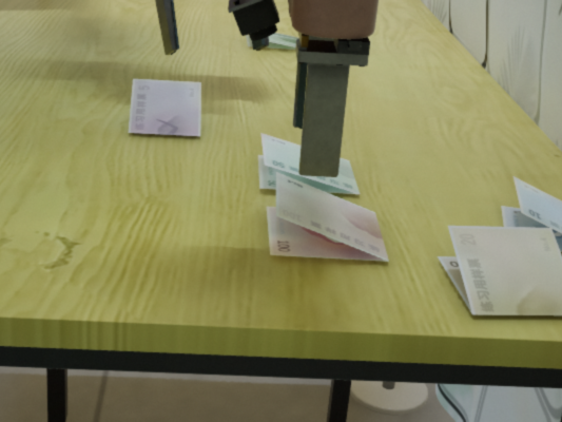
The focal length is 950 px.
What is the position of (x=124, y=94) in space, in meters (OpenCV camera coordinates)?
(-0.142, -0.106, 0.858)

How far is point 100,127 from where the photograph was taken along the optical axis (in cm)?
77.2

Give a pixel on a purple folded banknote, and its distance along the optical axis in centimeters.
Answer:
(176, 102), 78.8 centimeters

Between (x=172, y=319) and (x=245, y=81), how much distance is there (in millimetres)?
463

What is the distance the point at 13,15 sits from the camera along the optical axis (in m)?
1.101

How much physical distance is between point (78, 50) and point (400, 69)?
342mm

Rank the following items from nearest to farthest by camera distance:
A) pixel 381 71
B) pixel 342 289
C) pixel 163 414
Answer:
1. pixel 342 289
2. pixel 381 71
3. pixel 163 414

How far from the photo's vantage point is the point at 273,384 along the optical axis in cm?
177.3

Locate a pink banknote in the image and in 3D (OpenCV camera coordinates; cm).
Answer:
(316,214), at (2.3, 0.2, 60.1)

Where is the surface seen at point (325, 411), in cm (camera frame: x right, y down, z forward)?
(8.0, 36.3, 170.7)

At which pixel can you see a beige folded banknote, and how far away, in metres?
(506, 271), 0.557 metres

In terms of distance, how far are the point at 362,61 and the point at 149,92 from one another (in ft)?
1.082

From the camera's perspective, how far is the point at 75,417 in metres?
1.632

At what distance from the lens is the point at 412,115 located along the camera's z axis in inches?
34.32

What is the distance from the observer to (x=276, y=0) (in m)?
1.306

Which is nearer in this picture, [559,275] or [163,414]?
[559,275]

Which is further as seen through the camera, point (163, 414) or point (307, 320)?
point (163, 414)

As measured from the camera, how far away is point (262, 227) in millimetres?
620

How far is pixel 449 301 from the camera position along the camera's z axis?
0.548m

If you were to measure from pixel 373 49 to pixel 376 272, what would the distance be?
0.569 m
